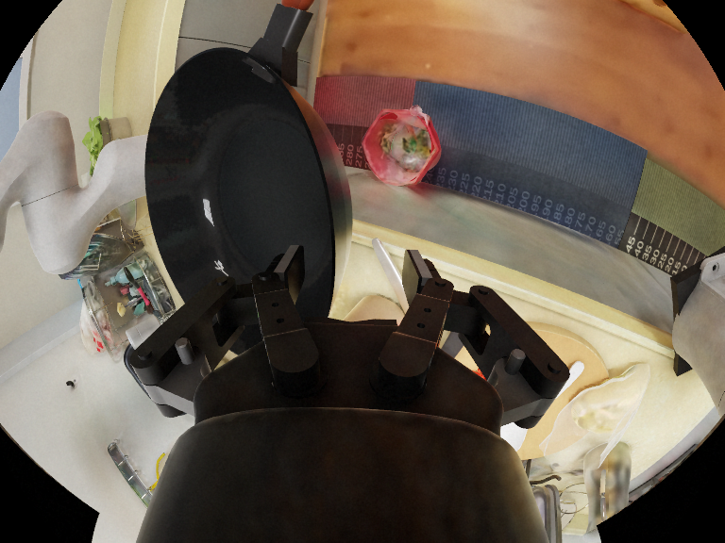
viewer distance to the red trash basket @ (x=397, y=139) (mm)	944
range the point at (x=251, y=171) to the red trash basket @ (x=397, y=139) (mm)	824
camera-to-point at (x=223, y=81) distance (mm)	184
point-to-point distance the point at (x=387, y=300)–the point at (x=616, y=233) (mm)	1059
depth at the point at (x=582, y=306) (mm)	297
